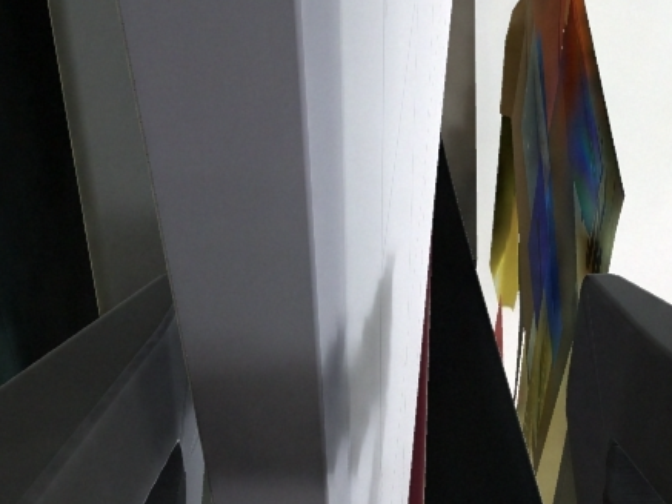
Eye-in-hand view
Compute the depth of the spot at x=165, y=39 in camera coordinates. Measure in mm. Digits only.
50
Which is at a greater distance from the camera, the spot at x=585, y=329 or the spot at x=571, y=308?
spot at x=571, y=308
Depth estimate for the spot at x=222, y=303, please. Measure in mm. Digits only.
62
